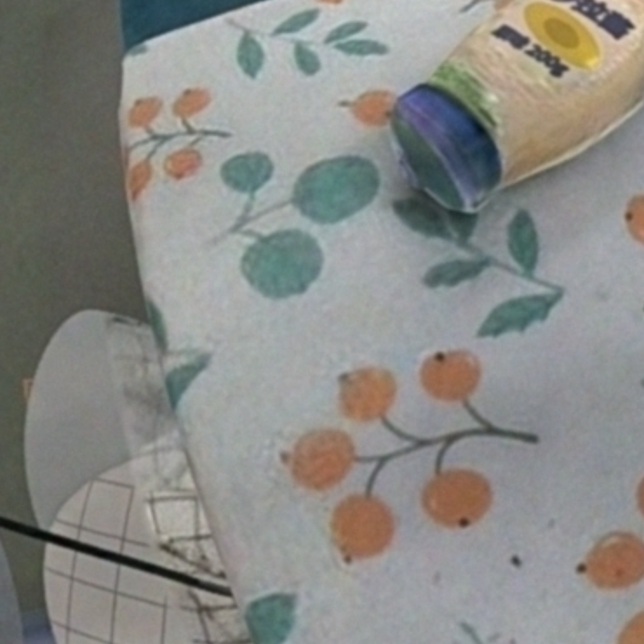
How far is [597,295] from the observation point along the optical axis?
20.7 cm

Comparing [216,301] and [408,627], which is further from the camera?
[216,301]

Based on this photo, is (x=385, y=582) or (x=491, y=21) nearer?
(x=385, y=582)

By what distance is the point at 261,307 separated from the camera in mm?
230

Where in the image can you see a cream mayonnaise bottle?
(596, 60)

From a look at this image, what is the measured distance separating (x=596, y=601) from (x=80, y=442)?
0.459 m

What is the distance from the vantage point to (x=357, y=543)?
7.58 inches

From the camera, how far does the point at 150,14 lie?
0.317m

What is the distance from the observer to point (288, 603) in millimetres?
189

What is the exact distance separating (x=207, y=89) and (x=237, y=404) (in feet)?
0.504

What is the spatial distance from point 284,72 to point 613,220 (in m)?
0.165

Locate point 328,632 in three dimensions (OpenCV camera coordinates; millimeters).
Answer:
(-2, 100, 183)

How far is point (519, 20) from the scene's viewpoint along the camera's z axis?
214 mm

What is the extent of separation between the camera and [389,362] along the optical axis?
0.699 ft

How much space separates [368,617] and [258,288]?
12.4cm

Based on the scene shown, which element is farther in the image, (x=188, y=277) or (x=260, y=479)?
(x=188, y=277)

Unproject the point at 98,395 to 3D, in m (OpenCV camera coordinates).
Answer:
(-0.202, 0.072, 0.534)

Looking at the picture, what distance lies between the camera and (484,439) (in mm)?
197
